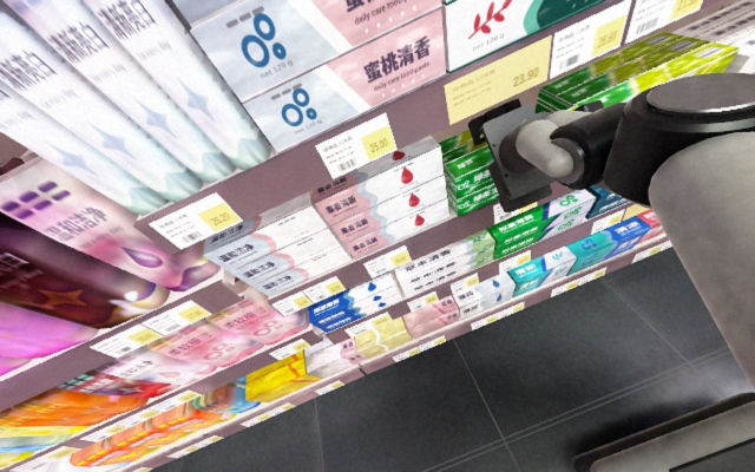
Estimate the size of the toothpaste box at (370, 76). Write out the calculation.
Real size ~ 19.7 cm
Edges: (260, 129), (443, 41)
Size in pixels = sqrt((443 - 260)**2 + (129 - 41)**2) = 203 px
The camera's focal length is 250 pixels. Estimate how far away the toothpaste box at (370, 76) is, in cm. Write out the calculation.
Depth = focal length * real size / size in pixels = 250 * 19.7 / 203 = 24.3 cm
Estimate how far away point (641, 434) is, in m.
0.63
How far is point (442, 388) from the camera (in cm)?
87.7
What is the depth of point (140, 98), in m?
0.21
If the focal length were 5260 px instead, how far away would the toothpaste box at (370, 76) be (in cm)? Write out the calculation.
Depth = focal length * real size / size in pixels = 5260 * 19.7 / 203 = 510.5 cm
